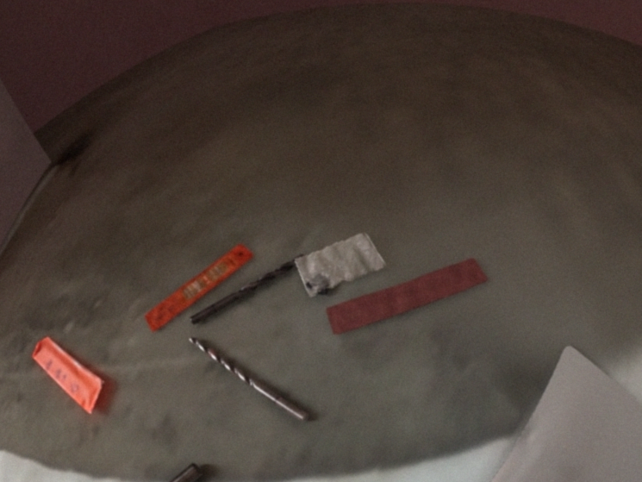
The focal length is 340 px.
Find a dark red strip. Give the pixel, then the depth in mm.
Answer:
[383, 309], 220 mm

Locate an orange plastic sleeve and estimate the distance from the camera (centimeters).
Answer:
[66,366], 21.6 centimeters

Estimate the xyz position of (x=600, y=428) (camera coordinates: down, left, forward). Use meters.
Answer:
(0.105, -0.172, 0.130)

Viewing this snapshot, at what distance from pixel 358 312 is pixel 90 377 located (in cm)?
21.6

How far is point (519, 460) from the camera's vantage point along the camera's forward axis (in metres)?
0.134

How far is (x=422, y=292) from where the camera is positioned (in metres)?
0.223

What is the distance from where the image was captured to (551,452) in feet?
0.430

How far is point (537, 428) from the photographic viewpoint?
0.143 meters

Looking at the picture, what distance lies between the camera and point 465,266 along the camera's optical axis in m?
0.233

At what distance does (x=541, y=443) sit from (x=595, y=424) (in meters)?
0.041

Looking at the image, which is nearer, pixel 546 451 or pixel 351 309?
pixel 546 451

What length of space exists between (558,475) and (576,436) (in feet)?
0.083

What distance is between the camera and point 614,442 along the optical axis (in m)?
0.120

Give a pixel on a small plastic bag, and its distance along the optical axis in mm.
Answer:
(339,267), 244 mm

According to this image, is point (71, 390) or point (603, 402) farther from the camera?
point (71, 390)

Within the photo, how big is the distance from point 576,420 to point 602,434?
2.3 centimetres

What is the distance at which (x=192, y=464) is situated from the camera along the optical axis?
0.508ft

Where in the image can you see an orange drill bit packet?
(190, 291)

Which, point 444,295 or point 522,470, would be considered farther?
point 444,295

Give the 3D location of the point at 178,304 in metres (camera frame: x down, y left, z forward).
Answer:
(0.051, 0.115, 0.251)

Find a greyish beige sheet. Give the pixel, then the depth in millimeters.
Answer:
(584,478), 113 millimeters

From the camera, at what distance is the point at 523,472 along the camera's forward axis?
128mm
